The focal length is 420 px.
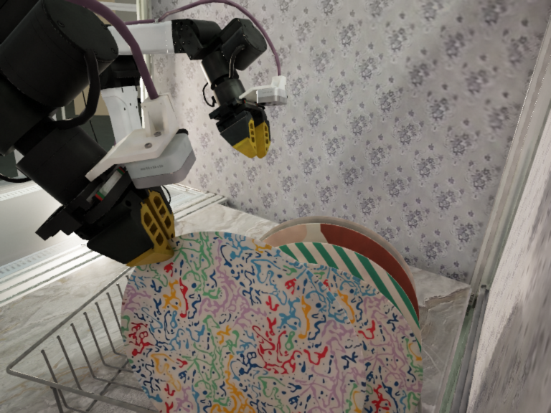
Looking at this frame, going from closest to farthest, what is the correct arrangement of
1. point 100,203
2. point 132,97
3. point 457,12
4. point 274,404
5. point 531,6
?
point 100,203 < point 274,404 < point 531,6 < point 457,12 < point 132,97

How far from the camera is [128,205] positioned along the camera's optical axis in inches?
13.55

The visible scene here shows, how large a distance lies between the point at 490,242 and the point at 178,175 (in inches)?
32.50

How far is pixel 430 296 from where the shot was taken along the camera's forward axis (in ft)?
2.833

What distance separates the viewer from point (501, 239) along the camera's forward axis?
2.958 feet

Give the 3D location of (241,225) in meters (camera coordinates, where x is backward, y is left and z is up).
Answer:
(-1.105, 0.089, -0.050)

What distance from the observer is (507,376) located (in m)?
0.366

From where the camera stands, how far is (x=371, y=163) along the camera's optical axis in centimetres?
101.3

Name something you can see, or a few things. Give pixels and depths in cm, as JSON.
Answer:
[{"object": "grey wire dish rack", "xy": [16, 361], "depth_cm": 46.4}]

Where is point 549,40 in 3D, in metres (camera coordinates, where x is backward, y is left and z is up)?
(-0.764, -0.498, 0.301)

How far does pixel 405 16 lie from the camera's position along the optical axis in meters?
0.883

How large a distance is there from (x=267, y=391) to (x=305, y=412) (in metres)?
0.040

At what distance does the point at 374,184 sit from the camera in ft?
3.361

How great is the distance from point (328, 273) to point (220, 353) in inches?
5.45

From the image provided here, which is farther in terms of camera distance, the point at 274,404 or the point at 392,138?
the point at 392,138

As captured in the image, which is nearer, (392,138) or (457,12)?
(457,12)

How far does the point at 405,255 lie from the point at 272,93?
0.564m

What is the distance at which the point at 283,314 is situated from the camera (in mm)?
374
